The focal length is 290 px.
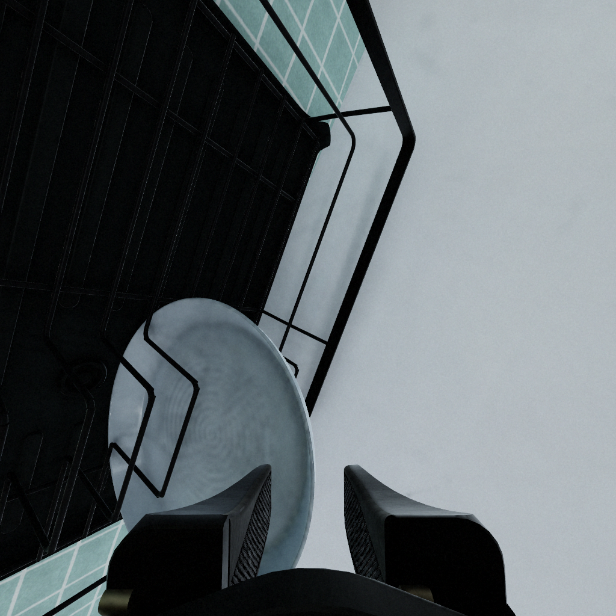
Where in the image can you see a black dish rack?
(370, 31)

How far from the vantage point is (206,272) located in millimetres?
267

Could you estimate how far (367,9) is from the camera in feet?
0.486

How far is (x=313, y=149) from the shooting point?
28.7cm

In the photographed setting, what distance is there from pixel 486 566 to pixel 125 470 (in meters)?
0.258

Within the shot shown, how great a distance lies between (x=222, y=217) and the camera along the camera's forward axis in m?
0.260

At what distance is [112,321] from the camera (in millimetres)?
216

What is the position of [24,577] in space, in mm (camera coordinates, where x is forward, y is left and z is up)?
(248, 240, -228)

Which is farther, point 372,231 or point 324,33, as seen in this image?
point 324,33

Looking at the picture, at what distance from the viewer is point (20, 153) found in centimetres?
15.0

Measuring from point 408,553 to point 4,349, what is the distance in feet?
0.747

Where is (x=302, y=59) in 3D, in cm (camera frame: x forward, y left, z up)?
(19.1, 0.4, 16.2)

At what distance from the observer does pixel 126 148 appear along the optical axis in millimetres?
185

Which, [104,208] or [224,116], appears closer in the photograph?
[104,208]

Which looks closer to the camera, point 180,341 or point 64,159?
point 64,159

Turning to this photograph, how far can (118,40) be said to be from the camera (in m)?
0.146

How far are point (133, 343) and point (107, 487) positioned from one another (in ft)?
0.484

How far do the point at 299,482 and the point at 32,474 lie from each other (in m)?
0.197
